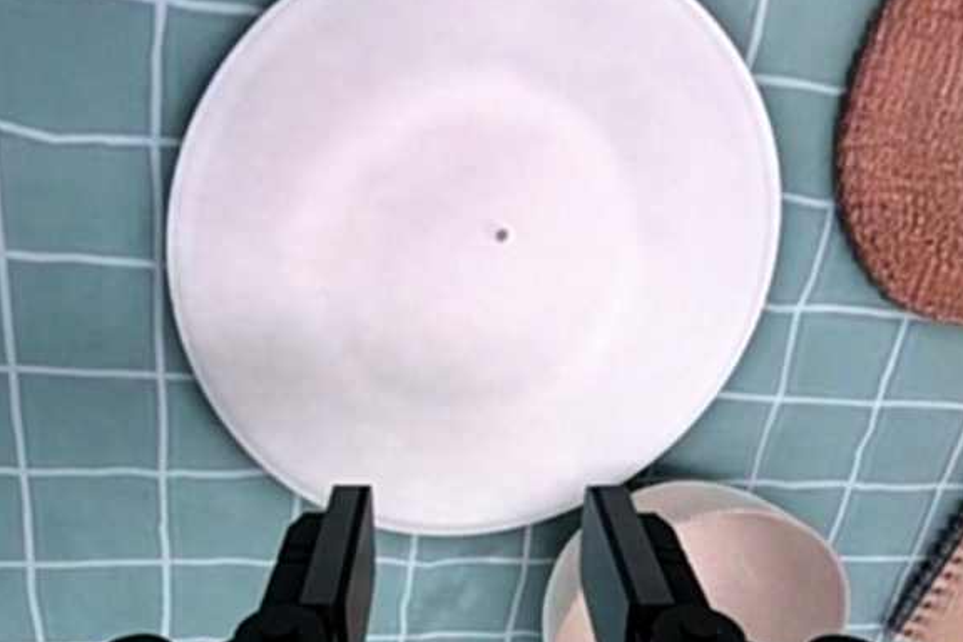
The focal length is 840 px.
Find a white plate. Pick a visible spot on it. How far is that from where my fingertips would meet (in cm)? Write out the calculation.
Where the fingertips would meet: at (479, 544), depth ≈ 15.2 cm
White plate: at (535, 173), depth ≈ 27.9 cm
Forward = object depth - fingertip depth = 27.9 - 15.2 = 12.7 cm
Right of the fingertips ≈ 2.3 cm
Down from the fingertips ≈ -10.5 cm
Total distance = √(forward² + right² + down²) = √(12.7² + 2.3² + (-10.5)²) = 16.6 cm
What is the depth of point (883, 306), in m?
0.33
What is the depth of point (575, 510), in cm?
34.4
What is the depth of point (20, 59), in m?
0.24
